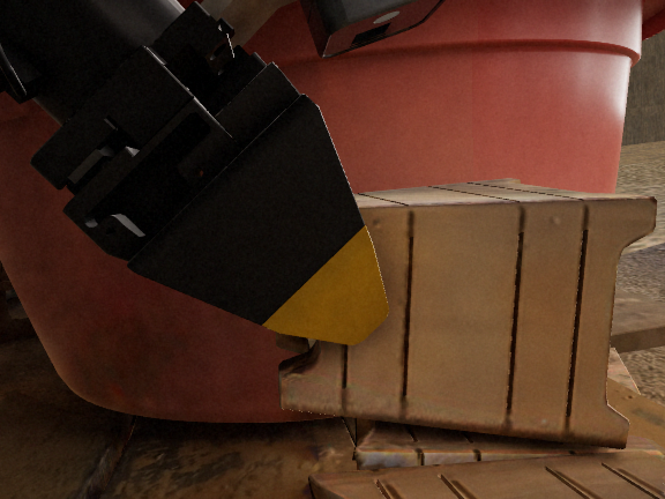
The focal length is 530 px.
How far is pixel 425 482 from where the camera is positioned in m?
0.151

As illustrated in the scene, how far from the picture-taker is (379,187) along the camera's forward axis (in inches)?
11.64

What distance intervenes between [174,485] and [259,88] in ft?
0.854

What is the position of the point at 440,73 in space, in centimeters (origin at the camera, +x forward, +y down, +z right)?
(28.9, -9.5, 5.8)

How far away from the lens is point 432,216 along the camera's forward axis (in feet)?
0.521

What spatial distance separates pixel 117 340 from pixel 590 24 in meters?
0.360

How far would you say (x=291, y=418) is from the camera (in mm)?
345

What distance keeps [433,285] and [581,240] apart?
45 millimetres

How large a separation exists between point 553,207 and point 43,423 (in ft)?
1.378

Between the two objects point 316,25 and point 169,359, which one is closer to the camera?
point 316,25

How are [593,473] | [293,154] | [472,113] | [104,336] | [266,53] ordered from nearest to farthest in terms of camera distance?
[293,154] < [593,473] < [266,53] < [472,113] < [104,336]

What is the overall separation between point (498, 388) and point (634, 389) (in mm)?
284

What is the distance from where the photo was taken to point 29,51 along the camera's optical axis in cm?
15.2

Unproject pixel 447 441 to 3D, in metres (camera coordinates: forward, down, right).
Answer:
(0.170, 0.061, 0.037)

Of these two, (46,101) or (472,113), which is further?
(472,113)

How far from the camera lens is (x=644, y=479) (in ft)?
0.510

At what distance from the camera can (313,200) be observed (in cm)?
13.0

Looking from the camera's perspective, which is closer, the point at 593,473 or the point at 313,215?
the point at 313,215

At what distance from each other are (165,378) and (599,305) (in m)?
0.275

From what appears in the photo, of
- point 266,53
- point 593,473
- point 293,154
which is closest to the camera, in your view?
point 293,154

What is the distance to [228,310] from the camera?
0.131m

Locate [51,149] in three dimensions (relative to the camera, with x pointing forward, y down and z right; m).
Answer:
(0.131, -0.025, -0.070)

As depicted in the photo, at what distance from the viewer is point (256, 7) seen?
0.179m
